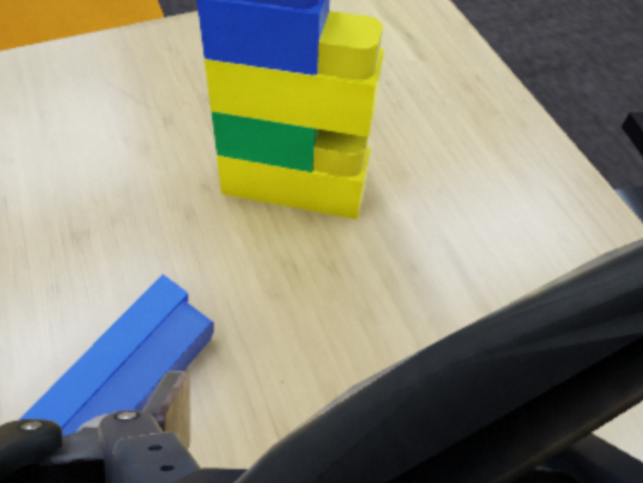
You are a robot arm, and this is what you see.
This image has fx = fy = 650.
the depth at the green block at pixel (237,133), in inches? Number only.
15.4
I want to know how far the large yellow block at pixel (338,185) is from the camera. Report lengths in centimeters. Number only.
40.9
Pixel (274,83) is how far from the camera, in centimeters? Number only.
35.4
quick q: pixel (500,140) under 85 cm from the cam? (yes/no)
Yes.
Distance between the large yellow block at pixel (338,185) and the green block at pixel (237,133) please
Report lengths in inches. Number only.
2.8
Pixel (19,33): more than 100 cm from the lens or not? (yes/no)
Yes.
